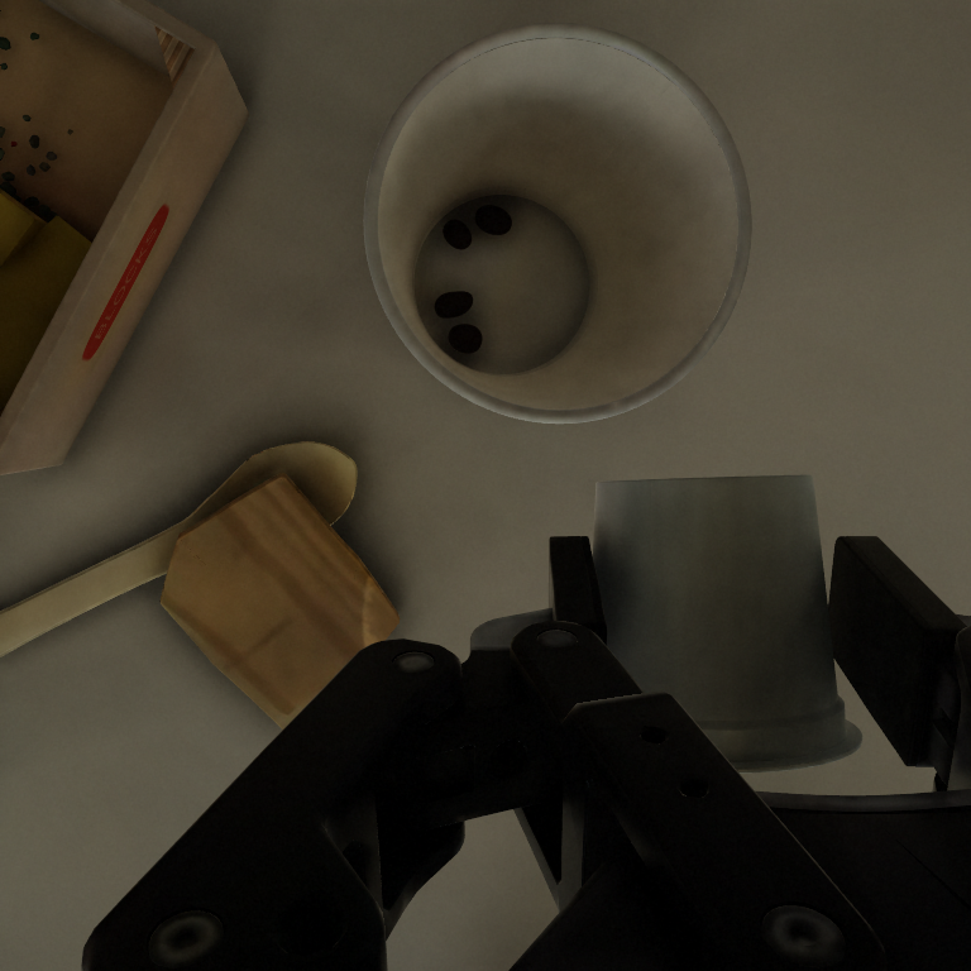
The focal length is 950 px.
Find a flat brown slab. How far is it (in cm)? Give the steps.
Location: (283, 567)
Opposite edges: (205, 654), (340, 537)
Size in pixels = sqrt((340 - 205)^2 + (654 - 537)^2) = 179 px
Actual size ≈ 6.0 cm
Distance from the camera = focal length * actual size / size in pixels = 950 * 6.0 / 179 = 31.8 cm
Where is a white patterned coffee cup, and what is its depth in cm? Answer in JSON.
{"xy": [631, 205], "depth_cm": 27.3}
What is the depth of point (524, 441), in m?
0.33
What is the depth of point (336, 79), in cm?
31.5
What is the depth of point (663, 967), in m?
0.08
